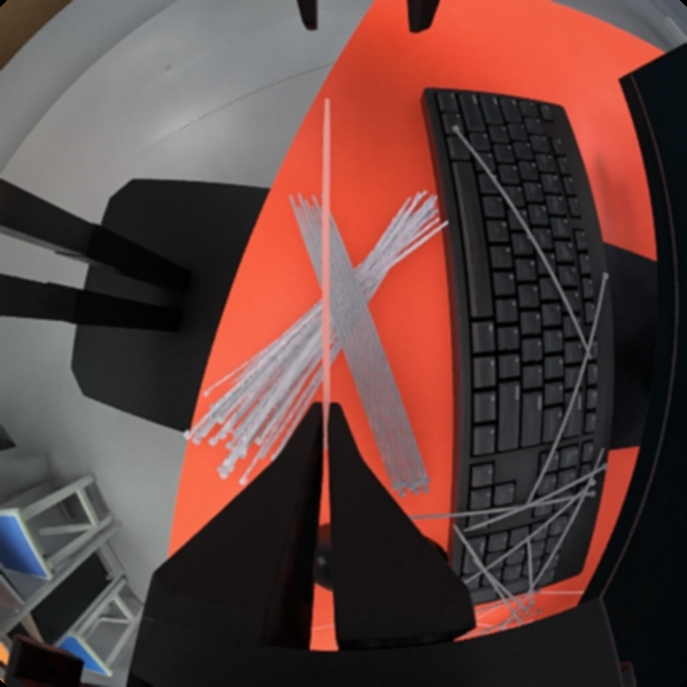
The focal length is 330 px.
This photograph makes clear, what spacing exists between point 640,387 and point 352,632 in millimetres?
325

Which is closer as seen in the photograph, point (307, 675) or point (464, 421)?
point (307, 675)

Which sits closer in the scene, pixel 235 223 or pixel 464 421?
pixel 464 421

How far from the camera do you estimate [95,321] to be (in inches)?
15.89

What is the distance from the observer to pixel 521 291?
0.200 meters

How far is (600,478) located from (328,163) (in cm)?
29.2

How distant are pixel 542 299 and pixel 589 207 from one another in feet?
0.322

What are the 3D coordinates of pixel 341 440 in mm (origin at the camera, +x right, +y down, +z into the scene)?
(-1, 24, 80)

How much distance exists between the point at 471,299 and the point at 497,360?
0.142 feet

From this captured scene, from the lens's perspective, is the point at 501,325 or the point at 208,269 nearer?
the point at 501,325

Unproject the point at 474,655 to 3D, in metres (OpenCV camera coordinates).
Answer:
(0.017, 0.040, 0.027)

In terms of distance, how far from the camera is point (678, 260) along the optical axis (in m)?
0.131

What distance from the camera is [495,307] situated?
7.98 inches

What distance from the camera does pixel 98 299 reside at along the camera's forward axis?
0.400 meters

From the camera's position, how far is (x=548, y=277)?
0.200 meters

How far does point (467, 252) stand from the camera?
0.662 feet

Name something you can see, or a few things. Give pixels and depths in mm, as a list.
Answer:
- loose pink cable tie (325,179): 99 mm
- black keyboard (536,357): 197 mm

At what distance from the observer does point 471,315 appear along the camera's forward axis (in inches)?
8.01
